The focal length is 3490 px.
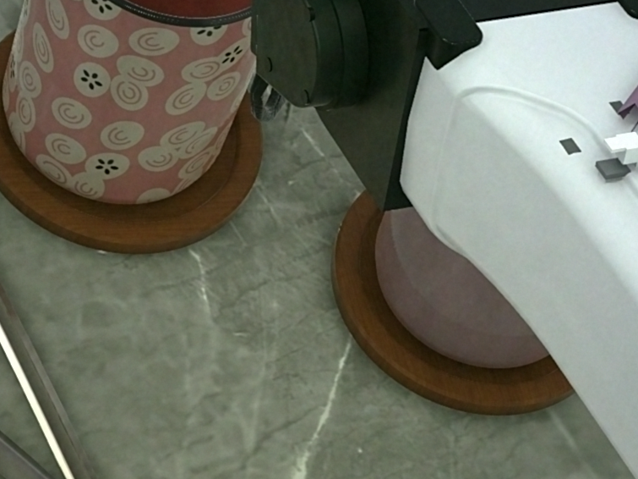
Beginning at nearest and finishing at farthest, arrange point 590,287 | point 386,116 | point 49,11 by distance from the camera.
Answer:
point 590,287
point 386,116
point 49,11

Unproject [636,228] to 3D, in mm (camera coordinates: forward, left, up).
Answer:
(789, -72, 2)

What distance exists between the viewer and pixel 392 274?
125.4 centimetres

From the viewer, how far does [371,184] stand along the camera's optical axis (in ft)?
2.855

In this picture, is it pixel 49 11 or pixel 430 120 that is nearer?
pixel 430 120

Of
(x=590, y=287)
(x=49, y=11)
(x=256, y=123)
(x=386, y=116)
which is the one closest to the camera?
(x=590, y=287)

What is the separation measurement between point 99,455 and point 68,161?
109mm

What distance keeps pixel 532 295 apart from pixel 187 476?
1.346 feet

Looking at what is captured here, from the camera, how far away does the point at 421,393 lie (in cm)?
125.7

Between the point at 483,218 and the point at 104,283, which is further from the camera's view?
the point at 104,283

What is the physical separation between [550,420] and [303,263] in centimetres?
10.7

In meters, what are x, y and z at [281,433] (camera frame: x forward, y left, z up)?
(1.235, 0.013, -0.069)

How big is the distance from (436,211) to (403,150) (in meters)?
0.019

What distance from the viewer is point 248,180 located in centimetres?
128.5

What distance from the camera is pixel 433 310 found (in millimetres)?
1243

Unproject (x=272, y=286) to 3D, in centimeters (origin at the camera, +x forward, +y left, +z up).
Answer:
(127.1, 1.7, -1.7)

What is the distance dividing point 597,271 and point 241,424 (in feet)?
1.490

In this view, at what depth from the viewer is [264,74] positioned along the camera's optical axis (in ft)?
2.904

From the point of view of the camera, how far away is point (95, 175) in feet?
4.090

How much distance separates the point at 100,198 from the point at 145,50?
90mm

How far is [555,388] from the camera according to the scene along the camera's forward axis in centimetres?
126.6

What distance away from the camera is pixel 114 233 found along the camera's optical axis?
1.255 meters

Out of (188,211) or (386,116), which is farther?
(188,211)
